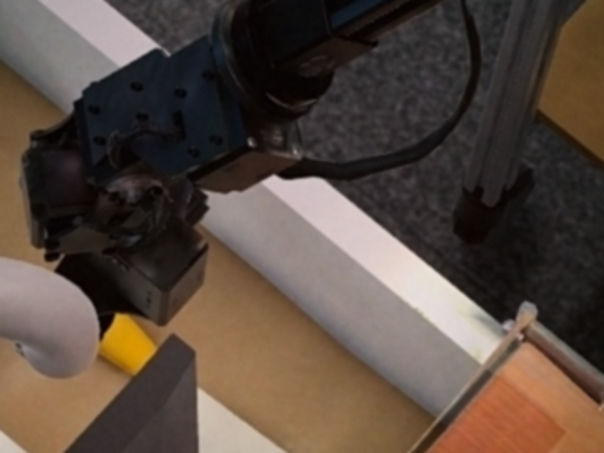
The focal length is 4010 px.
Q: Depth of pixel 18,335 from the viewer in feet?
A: 4.4
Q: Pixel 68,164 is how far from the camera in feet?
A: 4.8
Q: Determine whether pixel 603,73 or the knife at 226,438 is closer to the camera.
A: knife at 226,438
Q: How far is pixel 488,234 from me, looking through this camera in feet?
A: 6.9
